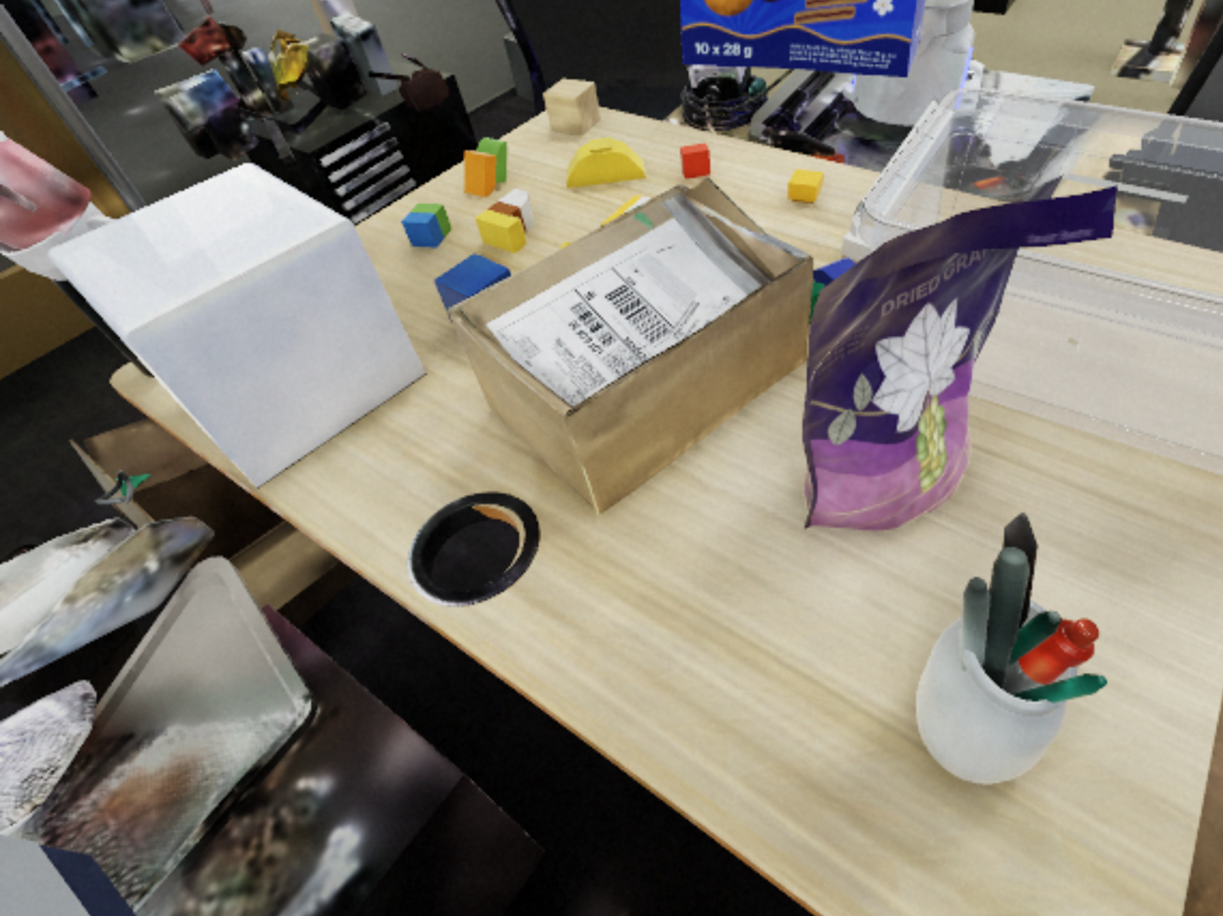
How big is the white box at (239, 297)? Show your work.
Real size ≈ 22.7 cm
Opposite edges: (170, 195), (334, 436)
Size in pixels = √((334 - 170)² + (436 - 195)²) = 292 px
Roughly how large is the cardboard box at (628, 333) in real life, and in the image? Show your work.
Real size ≈ 25.8 cm
Opposite edges: (506, 426), (765, 232)
Size in pixels = √((765 - 506)² + (426 - 232)²) = 324 px
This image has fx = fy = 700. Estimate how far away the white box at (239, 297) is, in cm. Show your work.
Distance from the camera = focal length × real size / size in pixels = 700 × 22.7 / 292 = 54.4 cm
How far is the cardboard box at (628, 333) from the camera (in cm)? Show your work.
Distance from the camera = focal length × real size / size in pixels = 700 × 25.8 / 324 = 55.7 cm
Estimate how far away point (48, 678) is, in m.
1.09
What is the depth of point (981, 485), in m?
0.51
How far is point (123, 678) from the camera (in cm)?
91.6
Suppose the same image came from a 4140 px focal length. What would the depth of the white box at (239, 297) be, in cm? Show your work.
Distance from the camera = focal length × real size / size in pixels = 4140 × 22.7 / 292 = 321.8 cm
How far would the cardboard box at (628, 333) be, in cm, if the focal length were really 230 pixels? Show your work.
Distance from the camera = focal length × real size / size in pixels = 230 × 25.8 / 324 = 18.3 cm
